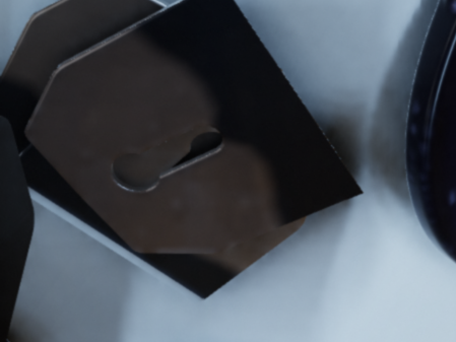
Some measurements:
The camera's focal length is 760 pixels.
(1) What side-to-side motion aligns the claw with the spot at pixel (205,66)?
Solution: It's 1.2 centimeters to the left.
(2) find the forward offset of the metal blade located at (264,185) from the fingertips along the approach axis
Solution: About 3.8 centimeters along the axis.
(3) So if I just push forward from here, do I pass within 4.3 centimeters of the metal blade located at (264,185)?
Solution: yes
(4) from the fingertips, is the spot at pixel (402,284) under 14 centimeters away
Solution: yes
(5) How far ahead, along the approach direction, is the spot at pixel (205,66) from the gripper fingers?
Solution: Something like 3.7 centimeters.
